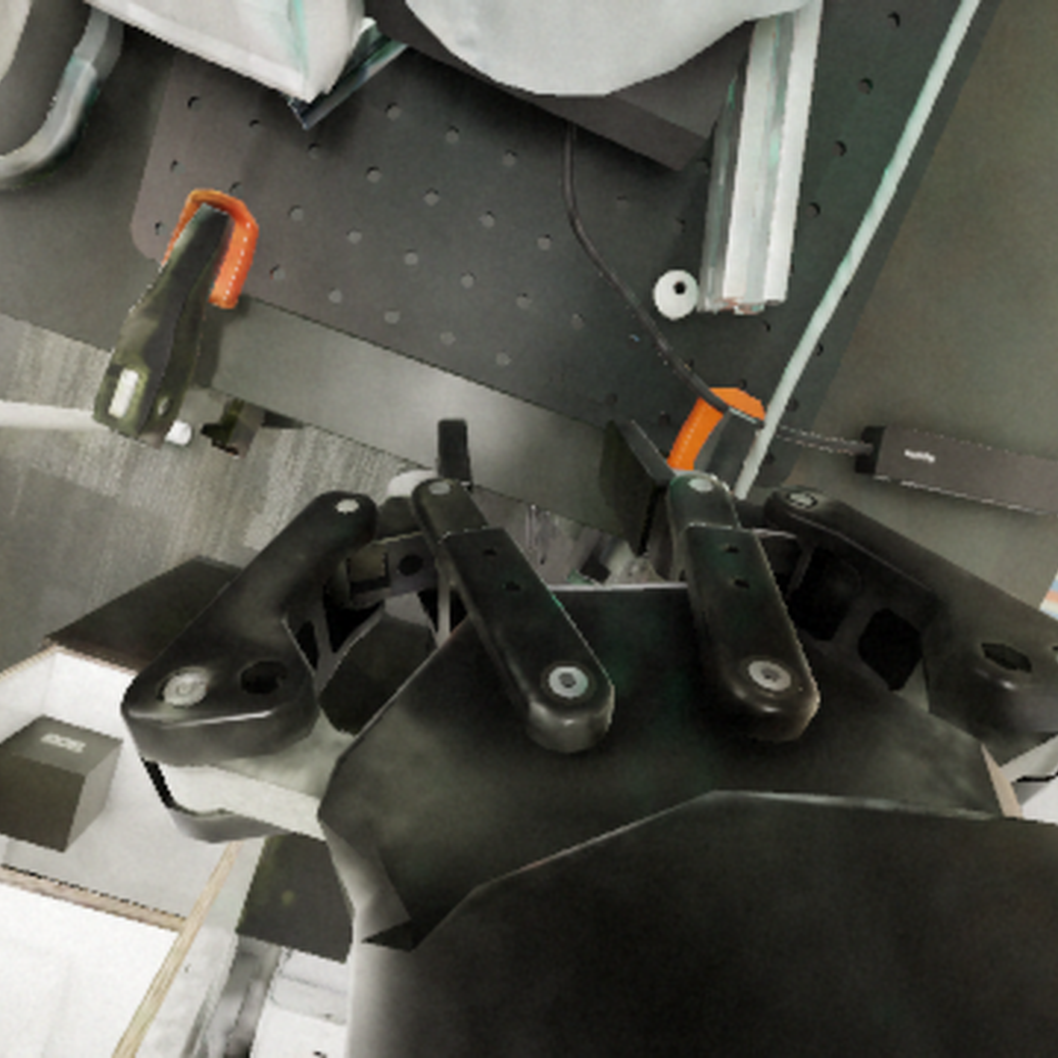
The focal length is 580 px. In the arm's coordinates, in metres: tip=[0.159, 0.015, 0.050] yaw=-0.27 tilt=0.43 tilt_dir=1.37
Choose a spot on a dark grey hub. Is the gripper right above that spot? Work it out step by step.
Dark grey hub: pixel (1003, 471)
Where the gripper would land: (499, 444)
Error right in the picture ≈ 0.224 m
Error up in the picture ≈ -0.015 m
Picture right, in the arm's axes = (cos(yaw), sin(yaw)) = (cos(-0.27), sin(-0.27)) = (0.964, -0.267)
Picture up, in the arm's axes = (-sin(yaw), cos(yaw)) = (0.267, 0.964)
Move = error right · picture right + error up · picture up = 0.224 · (0.964, -0.267) + (-0.015) · (0.267, 0.964) = (0.212, -0.074) m
New position = tip + move = (0.159, 0.015) + (0.212, -0.074) = (0.371, -0.059) m
Length of the move = √(0.212² + (-0.074)²) = 0.225 m
Lined up (within 0.02 m)? 0.225 ≥ 0.02, so no
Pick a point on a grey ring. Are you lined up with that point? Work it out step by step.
Grey ring: pixel (13, 168)
Where the gripper would land: (499, 444)
Error right in the picture ≈ -0.202 m
Error up in the picture ≈ 0.114 m
Picture right, in the arm's axes = (cos(yaw), sin(yaw)) = (cos(-0.27), sin(-0.27)) = (0.964, -0.267)
Picture up, in the arm's axes = (-sin(yaw), cos(yaw)) = (0.267, 0.964)
Move = error right · picture right + error up · picture up = -0.202 · (0.964, -0.267) + 0.114 · (0.267, 0.964) = (-0.164, 0.164) m
New position = tip + move = (0.159, 0.015) + (-0.164, 0.164) = (-0.005, 0.179) m
Length of the move = √((-0.164)² + 0.164²) = 0.232 m
Lined up (within 0.02 m)? 0.232 ≥ 0.02, so no
